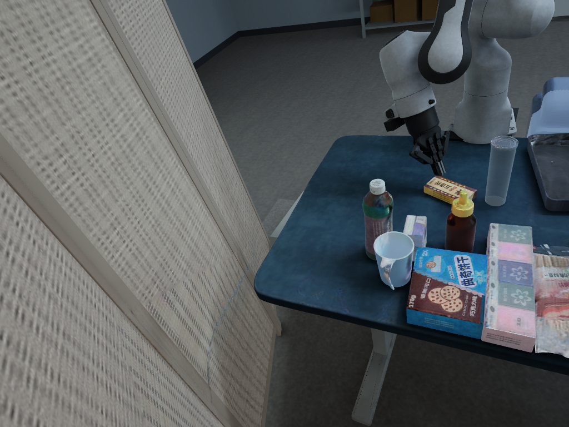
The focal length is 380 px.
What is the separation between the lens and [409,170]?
110.1cm

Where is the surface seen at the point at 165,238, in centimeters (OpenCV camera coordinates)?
(-25.7, 5.5, 83.1)

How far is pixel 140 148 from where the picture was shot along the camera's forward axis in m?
0.78

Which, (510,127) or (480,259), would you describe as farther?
(510,127)

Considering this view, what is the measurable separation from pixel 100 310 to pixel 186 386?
1.160 ft

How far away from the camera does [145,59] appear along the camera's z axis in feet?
2.81

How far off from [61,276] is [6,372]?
19.2 centimetres

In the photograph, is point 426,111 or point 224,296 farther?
point 224,296

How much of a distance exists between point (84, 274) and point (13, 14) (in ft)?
1.24

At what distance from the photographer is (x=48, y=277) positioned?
482mm

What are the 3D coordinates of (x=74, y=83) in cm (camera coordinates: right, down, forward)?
(-33.7, -20.8, 61.7)

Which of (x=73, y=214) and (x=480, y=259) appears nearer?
(x=73, y=214)

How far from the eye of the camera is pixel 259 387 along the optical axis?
4.391 feet

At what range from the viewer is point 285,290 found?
0.87 meters

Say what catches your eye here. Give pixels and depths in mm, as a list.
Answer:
- blue brown food box [435, 276]: 754 mm
- clear cup [497, 198]: 903 mm

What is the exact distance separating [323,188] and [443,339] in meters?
0.55

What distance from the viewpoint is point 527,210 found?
2.925 feet

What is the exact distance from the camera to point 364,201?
78.9 cm
